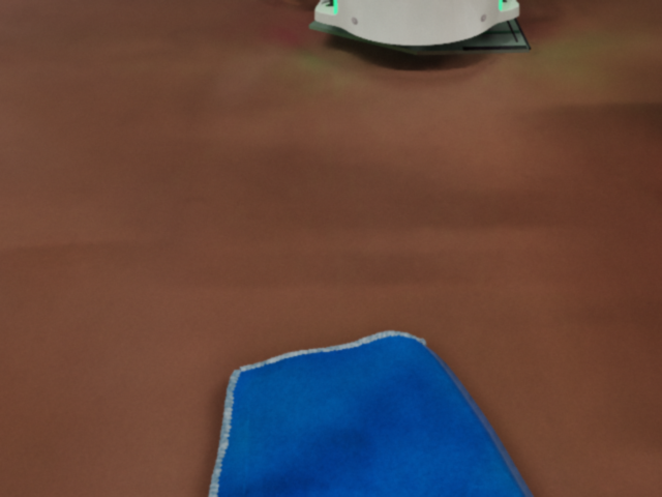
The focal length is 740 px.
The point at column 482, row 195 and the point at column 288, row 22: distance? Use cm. Around 36 cm, point to point.
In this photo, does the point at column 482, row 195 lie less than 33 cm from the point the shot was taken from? No.
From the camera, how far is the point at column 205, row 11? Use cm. It's about 80 cm away.
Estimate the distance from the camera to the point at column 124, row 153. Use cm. Roughly 57 cm.
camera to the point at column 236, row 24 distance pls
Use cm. It's about 77 cm away.
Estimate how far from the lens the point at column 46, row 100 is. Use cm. The point at column 46, row 100 sits about 65 cm away.
